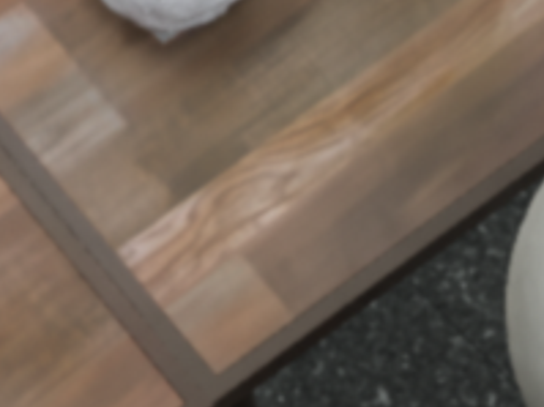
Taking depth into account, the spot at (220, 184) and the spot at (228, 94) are 0.055 m apart.
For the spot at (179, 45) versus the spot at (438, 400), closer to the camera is the spot at (179, 45).
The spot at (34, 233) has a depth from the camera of 1.006 m.
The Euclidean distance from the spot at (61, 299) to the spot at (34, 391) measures 0.053 m.
